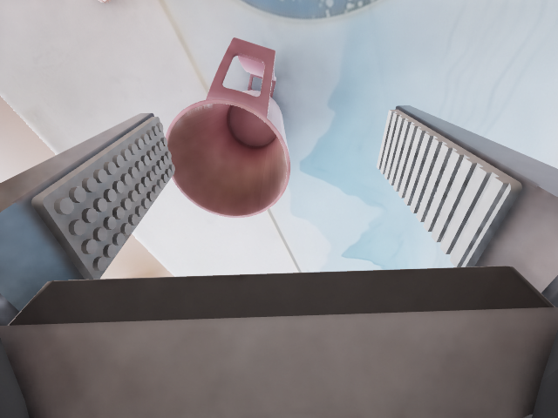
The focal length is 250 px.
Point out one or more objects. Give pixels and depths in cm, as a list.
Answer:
- mug [234, 159]: 21.9 cm

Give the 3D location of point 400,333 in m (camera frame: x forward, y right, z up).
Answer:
(0.021, 0.010, -0.011)

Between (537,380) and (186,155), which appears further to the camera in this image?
(186,155)

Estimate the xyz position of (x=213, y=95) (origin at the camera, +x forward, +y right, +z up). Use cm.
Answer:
(12.7, -3.4, 5.8)

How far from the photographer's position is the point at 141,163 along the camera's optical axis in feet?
0.238

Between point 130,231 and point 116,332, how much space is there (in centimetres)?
5.1

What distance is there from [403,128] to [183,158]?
135mm

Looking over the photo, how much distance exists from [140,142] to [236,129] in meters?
0.172

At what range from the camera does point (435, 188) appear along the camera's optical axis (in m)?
0.063

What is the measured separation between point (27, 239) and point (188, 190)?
12.6 cm

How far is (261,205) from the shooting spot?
6.61 inches

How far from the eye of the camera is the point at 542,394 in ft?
0.054

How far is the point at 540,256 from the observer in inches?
1.60

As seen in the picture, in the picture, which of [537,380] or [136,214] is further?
[136,214]

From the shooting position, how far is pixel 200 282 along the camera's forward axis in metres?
0.026

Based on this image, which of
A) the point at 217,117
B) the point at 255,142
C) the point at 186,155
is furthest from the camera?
the point at 255,142

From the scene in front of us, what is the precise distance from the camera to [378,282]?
2.6 centimetres

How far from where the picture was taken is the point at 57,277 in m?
0.047
